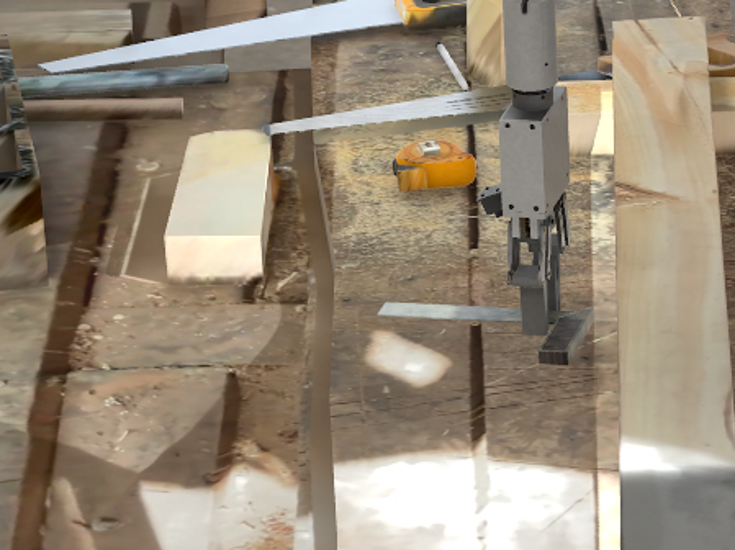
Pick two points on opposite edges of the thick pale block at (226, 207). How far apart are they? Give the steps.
Real size ≈ 9.9 cm
Edge pixels: (173, 202), (269, 212)
Size in pixels = √((269 - 173)² + (212 - 202)²) = 97 px
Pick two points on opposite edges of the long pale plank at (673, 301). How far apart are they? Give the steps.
Real size ≈ 9.9 cm
Edge pixels: (617, 303), (726, 301)
Size in pixels = √((726 - 617)² + (303 - 301)²) = 109 px
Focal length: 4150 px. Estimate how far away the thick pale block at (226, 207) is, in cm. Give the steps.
Distance = focal length × real size / size in pixels = 4150 × 9.9 / 97 = 423.6 cm
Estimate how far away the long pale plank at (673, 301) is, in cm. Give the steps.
Distance = focal length × real size / size in pixels = 4150 × 9.9 / 109 = 376.9 cm
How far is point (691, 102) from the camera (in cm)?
416.6
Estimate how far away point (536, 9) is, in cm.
365.9
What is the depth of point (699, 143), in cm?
407.5
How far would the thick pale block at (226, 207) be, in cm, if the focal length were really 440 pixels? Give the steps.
Distance = focal length × real size / size in pixels = 440 × 9.9 / 97 = 44.9 cm
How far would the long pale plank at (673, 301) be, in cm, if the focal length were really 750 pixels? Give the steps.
Distance = focal length × real size / size in pixels = 750 × 9.9 / 109 = 68.1 cm
